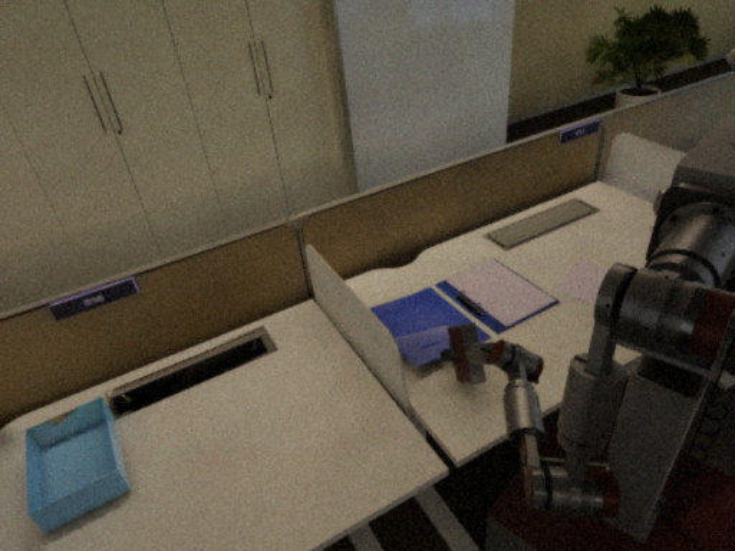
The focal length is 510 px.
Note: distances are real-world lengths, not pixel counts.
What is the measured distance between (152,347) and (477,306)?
1038 millimetres

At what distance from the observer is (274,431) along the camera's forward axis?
1337 mm

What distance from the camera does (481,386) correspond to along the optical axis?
1.37 metres

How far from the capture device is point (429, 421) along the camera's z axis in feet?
4.25

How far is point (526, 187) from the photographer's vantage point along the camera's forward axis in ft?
6.89

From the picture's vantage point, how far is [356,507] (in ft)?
3.76

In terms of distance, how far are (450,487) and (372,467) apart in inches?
33.73

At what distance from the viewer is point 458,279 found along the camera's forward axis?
1.76 metres

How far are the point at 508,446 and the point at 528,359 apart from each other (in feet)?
3.51

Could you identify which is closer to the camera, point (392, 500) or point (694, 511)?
point (392, 500)

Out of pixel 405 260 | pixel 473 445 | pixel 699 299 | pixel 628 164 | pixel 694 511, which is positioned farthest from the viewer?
pixel 628 164

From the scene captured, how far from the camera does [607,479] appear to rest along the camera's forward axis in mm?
882

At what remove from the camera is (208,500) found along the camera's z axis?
1194 millimetres

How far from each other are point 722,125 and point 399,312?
0.97m

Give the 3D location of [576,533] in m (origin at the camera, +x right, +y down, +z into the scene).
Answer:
(0.600, 0.741, 1.468)

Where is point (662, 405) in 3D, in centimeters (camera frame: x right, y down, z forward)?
(68.0, 29.9, 117.7)

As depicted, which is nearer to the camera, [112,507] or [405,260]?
[112,507]
